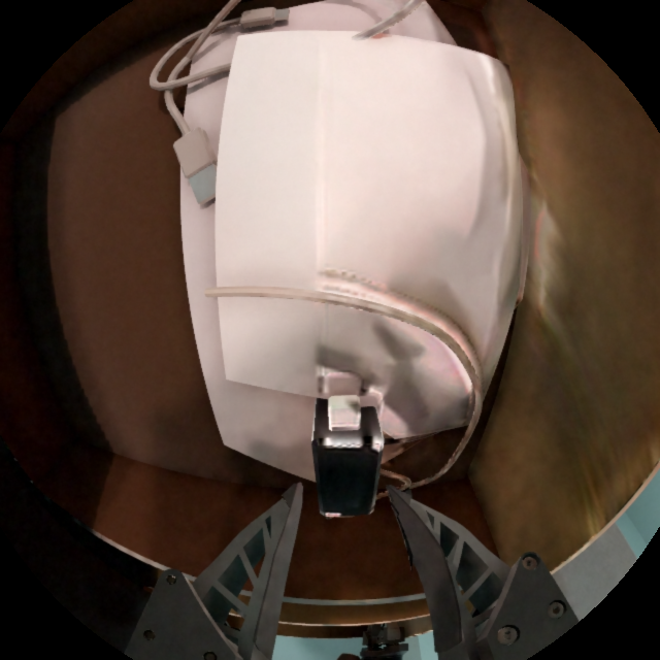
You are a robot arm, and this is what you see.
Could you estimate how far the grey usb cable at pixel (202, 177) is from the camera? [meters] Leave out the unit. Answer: 0.083
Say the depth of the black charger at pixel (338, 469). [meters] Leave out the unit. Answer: 0.098
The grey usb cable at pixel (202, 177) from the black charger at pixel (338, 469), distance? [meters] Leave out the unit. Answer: 0.129
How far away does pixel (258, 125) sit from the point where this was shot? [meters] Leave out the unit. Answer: 0.067
